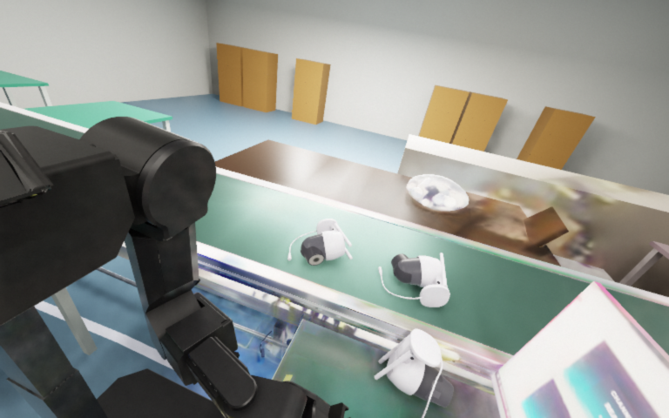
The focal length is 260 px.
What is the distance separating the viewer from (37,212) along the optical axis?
20.7 cm

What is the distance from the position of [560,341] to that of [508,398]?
0.554ft

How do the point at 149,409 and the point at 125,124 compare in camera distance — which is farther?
the point at 149,409

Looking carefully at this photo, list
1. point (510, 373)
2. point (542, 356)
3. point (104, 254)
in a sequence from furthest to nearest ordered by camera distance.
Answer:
point (510, 373) → point (542, 356) → point (104, 254)

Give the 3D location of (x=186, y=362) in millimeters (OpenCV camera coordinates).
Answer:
(-248, 258, 433)

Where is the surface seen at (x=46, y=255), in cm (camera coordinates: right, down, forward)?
(-24.6, 4.0, 22.1)

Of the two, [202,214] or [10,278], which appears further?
[202,214]

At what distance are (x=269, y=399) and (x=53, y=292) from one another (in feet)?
0.952

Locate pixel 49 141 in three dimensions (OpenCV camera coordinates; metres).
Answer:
(-0.271, -0.064, 0.245)

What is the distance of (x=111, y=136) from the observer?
0.979 feet

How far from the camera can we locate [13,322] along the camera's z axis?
318mm

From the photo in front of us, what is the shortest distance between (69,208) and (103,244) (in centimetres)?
5.2

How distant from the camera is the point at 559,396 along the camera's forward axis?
16.15 inches

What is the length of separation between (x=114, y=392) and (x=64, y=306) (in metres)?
0.426

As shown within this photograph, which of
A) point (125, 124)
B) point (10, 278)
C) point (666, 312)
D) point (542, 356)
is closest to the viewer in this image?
point (10, 278)

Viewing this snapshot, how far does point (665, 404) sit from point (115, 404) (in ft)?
4.326

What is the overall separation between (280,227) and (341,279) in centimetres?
29.5

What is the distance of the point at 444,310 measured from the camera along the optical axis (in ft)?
2.228

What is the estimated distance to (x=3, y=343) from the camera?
314 mm

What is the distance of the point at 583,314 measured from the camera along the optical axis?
0.418 meters

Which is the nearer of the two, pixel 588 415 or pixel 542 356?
pixel 588 415

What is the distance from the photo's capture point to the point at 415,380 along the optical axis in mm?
553

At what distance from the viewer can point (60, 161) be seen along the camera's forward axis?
217mm
